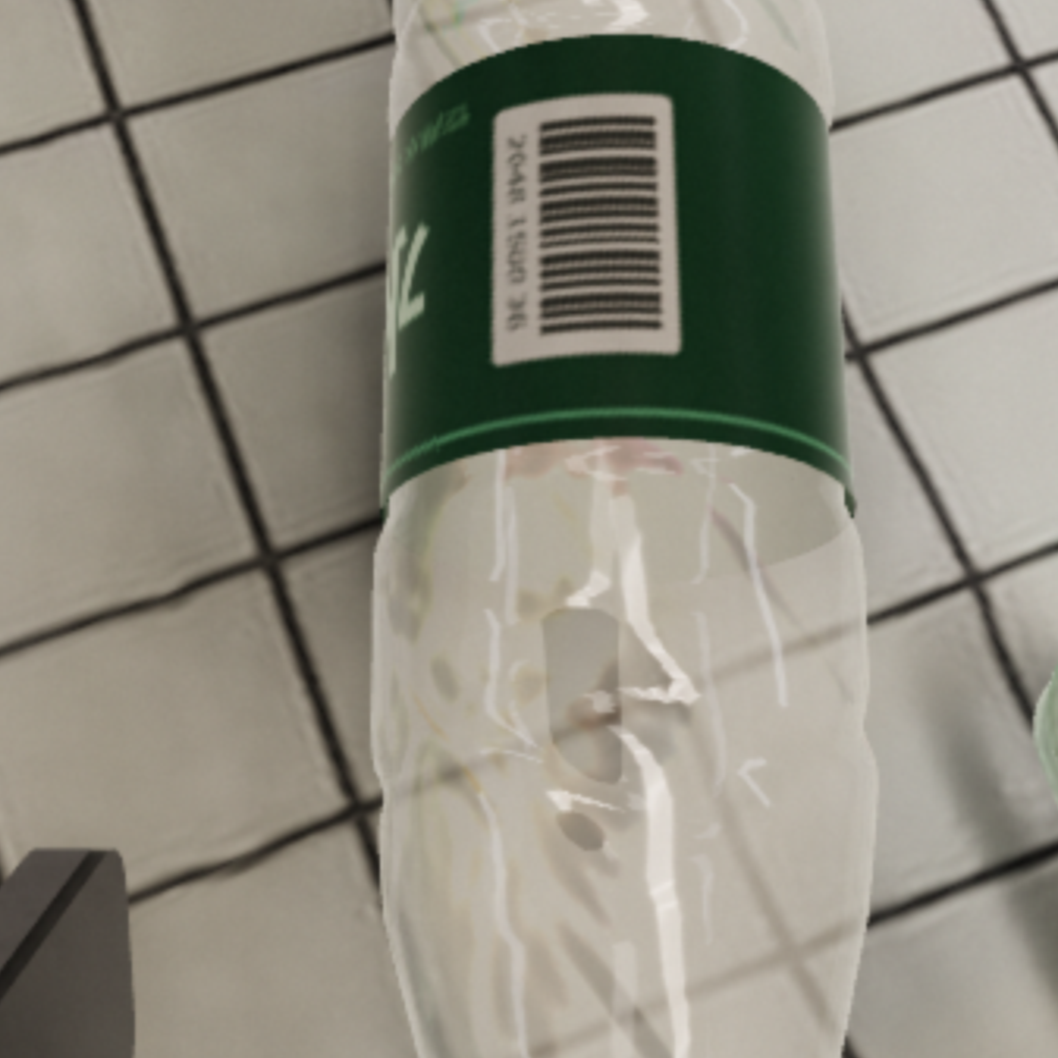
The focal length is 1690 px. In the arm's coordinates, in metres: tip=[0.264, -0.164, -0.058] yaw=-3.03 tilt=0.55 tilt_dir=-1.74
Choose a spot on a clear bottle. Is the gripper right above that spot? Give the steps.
Clear bottle: at (676, 820)
Where the gripper would land: (577, 950)
Gap right in the picture: about 0.011 m
Gap up in the picture: about 0.013 m
Picture right, in the arm's axes = (cos(yaw), sin(yaw)) = (cos(-3.03), sin(-3.03)) = (-0.994, -0.111)
Picture up, in the arm's axes = (-sin(yaw), cos(yaw)) = (0.111, -0.994)
Move = gap right * picture right + gap up * picture up = 0.011 * (-0.994, -0.111) + 0.013 * (0.111, -0.994) = (-0.009, -0.014) m
Goal = tip + move = (0.264, -0.164) + (-0.009, -0.014) = (0.255, -0.178) m
Distance to move = sqrt((-0.009)^2 + (-0.014)^2) = 0.017 m
Lined up (within 0.02 m)? 0.017 < 0.02, so yes
